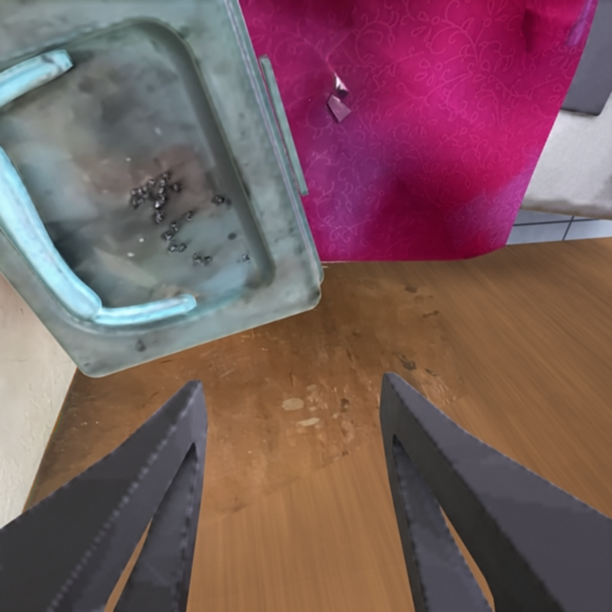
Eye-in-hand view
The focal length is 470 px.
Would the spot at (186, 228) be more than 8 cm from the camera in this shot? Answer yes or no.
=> yes
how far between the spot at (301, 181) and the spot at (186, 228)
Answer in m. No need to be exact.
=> Straight-line distance, the spot at (301, 181) to the spot at (186, 228): 0.05 m.
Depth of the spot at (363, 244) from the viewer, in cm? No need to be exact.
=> The camera is separated from the spot at (363, 244) by 32 cm.
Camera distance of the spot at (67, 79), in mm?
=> The camera is separated from the spot at (67, 79) by 147 mm.
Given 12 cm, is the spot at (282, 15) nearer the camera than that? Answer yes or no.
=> no
